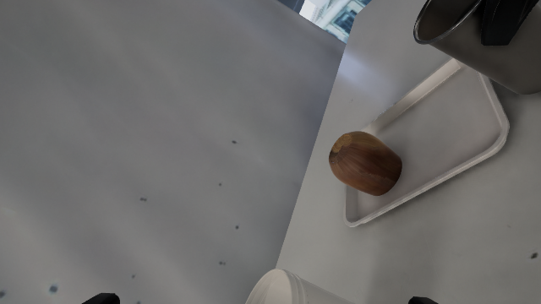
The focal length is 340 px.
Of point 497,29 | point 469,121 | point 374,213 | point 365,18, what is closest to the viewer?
point 497,29

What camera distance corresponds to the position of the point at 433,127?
43.7 centimetres

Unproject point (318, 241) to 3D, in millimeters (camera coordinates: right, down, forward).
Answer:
(78, 145, 552)

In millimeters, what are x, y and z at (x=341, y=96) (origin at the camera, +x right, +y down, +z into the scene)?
(157, -123, 757)

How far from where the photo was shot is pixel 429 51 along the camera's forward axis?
53.3 centimetres

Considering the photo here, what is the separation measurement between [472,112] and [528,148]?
3.46 inches

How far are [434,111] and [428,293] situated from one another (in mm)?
232

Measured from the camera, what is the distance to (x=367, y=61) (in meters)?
0.72

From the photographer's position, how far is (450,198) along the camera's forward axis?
363 mm

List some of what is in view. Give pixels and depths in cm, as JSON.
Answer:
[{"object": "white tray", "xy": [451, 110], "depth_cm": 42.2}, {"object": "brown wooden cup", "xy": [372, 165], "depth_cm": 42.8}]

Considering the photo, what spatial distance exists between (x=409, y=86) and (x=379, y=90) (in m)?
0.08

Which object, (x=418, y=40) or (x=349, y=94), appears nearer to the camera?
(x=418, y=40)

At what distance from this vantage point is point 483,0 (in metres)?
0.27

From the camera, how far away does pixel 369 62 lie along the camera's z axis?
71.2 cm

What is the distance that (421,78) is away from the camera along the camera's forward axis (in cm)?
51.8

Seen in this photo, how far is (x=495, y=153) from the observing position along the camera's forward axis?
33.7 centimetres

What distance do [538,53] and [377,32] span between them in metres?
0.49

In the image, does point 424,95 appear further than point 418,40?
Yes
